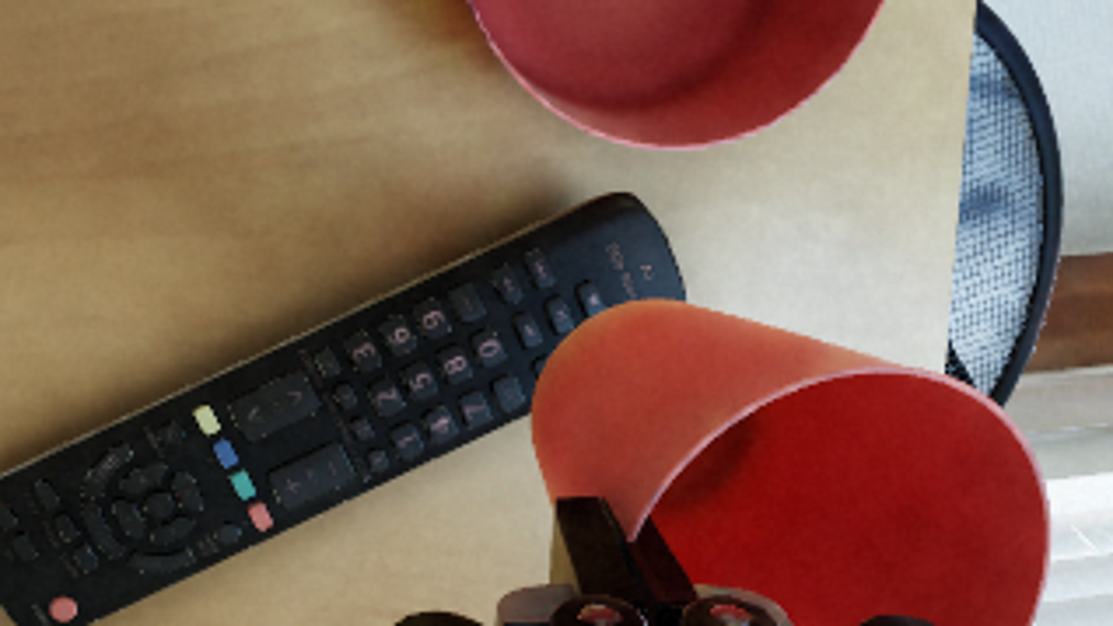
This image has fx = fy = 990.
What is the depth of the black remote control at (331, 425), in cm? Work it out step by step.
Physical size ≈ 4.9 cm
Edge pixels: (290, 339), (363, 492)
Apparent size = √((363 - 290)² + (492 - 339)²) = 170 px
Distance from the camera = focal length · physical size / apparent size = 990 · 4.9 / 170 = 28.5 cm
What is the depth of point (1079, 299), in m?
1.229
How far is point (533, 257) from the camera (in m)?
0.276
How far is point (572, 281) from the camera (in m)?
0.280
